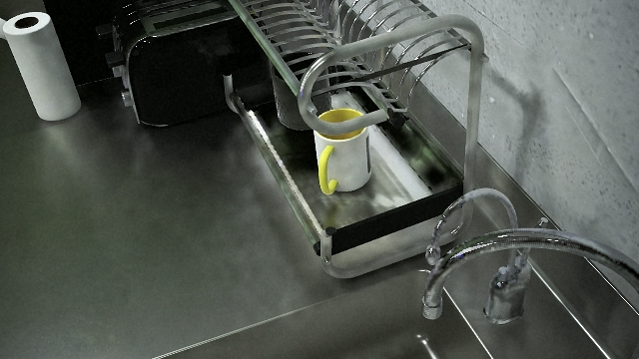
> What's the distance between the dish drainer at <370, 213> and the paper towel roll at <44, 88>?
~69.4 centimeters
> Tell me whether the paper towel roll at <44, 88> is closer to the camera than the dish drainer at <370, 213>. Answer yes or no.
No
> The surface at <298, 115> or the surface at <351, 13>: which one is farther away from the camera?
The surface at <351, 13> lies farther out.
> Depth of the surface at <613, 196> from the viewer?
That's 75.0 centimeters.
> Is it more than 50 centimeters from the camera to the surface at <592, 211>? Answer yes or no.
Yes
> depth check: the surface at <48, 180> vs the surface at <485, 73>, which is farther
The surface at <48, 180>.
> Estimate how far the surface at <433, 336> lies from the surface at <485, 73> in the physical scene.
I'd say 41.5 centimeters.
